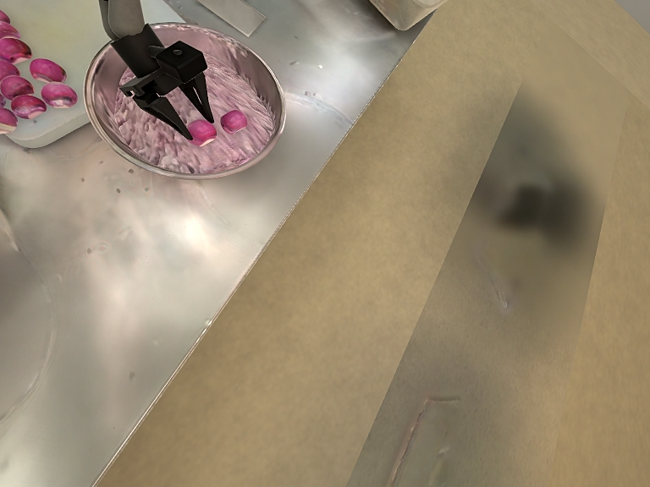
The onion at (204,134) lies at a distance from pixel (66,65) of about 32.8 cm.
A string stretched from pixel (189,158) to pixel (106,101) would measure 17.2 cm.
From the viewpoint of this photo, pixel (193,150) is 53.3 cm away.
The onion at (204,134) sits 50.8 cm from the camera.
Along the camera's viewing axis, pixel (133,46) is 40.5 cm out.
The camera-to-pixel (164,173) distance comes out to 50.4 cm.
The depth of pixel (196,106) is 51.2 cm.
